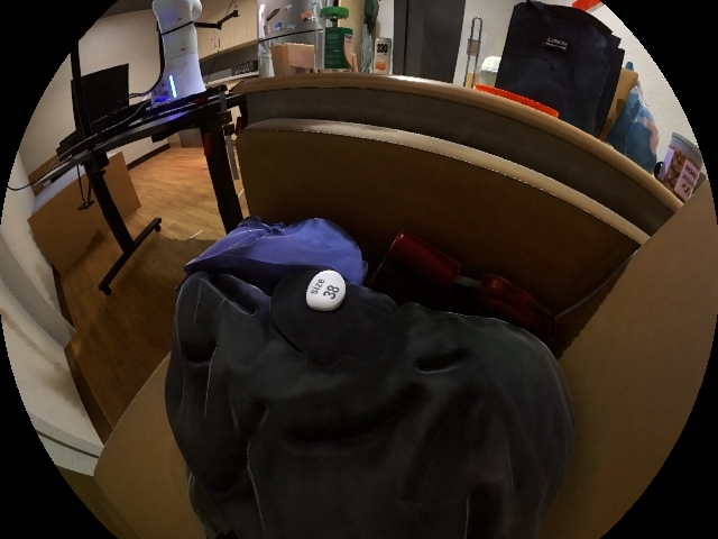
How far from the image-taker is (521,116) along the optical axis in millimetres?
215

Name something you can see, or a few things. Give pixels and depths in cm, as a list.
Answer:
- drink can (383, 65): 63.5 cm
- plastic bottle (339, 32): 33.1 cm

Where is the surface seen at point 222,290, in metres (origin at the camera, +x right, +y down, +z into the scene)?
(-0.140, 0.021, 0.230)

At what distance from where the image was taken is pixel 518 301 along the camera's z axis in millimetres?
236

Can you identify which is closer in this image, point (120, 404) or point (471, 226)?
point (471, 226)

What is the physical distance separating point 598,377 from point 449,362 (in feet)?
0.58

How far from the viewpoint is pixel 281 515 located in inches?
4.11

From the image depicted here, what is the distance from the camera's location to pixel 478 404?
137 mm

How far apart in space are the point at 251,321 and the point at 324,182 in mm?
196

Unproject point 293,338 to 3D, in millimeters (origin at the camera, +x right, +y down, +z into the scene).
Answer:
(-50, 53, 182)

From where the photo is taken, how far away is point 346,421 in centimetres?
13.6

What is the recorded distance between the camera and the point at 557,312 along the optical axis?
0.874 feet

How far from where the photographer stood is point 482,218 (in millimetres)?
245

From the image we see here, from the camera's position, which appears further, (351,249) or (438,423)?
(351,249)

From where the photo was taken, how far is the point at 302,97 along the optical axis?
32.6cm

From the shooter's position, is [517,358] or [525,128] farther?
[525,128]

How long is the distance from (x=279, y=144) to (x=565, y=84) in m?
0.52

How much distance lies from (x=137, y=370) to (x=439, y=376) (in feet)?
3.60
